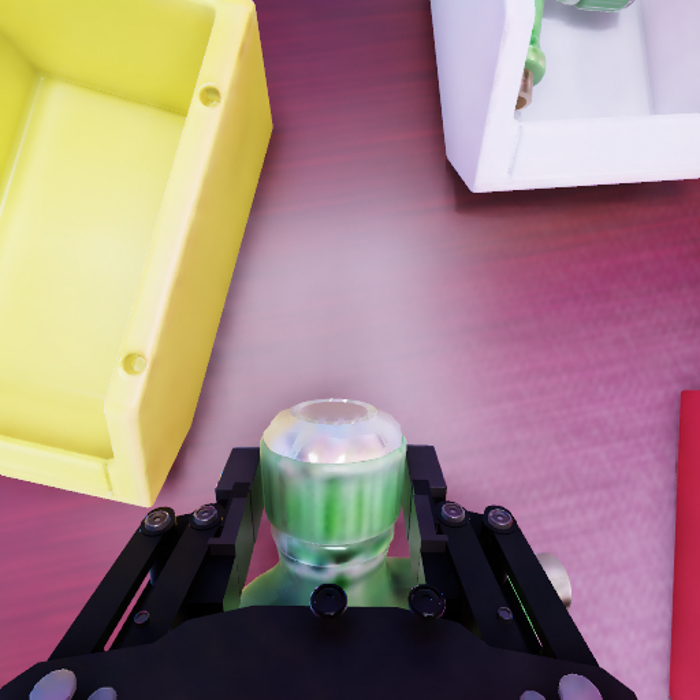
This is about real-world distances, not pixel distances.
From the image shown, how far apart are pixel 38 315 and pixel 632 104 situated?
1.015 feet

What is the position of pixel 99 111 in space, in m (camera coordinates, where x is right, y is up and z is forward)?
(-0.118, 0.112, 0.224)

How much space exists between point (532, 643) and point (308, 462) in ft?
0.189

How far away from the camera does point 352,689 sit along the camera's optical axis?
0.223 ft

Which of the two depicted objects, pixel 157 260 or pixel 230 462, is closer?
pixel 230 462

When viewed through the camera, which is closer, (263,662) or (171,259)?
(263,662)

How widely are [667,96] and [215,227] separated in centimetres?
22.9

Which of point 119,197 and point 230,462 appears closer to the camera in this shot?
point 230,462

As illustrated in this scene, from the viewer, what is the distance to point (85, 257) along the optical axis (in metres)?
0.220

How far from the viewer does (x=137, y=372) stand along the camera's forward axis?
0.151m

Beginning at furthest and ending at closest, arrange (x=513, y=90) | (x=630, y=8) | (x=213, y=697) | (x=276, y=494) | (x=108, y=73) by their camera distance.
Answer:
(x=630, y=8) → (x=108, y=73) → (x=513, y=90) → (x=276, y=494) → (x=213, y=697)

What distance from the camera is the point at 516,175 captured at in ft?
0.670

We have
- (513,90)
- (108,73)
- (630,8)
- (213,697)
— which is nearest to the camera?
(213,697)

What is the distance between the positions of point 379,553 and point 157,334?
0.294ft

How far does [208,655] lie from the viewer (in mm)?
72

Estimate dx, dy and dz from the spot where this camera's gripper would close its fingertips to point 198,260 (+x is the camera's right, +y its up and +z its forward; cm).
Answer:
(-4.8, 6.4, 3.2)

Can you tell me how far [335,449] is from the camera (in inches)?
4.36

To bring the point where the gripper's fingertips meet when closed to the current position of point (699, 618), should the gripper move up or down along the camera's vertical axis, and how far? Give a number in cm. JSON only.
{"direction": "down", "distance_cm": 9.1}

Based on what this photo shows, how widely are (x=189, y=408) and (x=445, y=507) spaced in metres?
0.138

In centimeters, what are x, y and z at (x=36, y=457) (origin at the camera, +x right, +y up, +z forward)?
(-11.3, -3.9, 17.2)

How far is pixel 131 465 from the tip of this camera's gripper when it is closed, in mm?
77

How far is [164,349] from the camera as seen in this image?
6.04 inches

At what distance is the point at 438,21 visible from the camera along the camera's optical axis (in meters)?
0.233

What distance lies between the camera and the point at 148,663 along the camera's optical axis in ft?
0.233

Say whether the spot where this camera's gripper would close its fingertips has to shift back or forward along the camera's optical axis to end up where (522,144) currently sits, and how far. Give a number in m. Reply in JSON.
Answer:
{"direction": "forward", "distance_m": 0.061}

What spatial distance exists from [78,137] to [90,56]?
0.038 meters

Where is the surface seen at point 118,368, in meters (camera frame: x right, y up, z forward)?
(-0.069, -0.006, 0.143)
